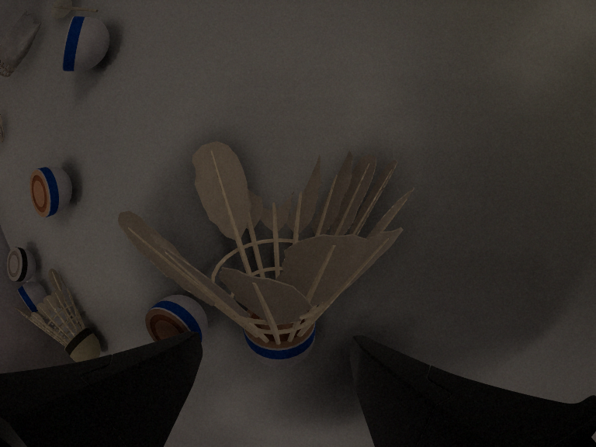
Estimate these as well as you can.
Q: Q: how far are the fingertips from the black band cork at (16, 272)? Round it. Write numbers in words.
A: Twenty-one centimetres.
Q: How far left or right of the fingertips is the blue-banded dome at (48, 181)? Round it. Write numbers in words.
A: Twelve centimetres left.
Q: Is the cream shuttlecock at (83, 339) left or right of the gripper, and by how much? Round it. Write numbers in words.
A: Fourteen centimetres left.
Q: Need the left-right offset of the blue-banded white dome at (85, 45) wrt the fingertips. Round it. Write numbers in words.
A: Eight centimetres left.
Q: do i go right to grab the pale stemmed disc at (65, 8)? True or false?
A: False.
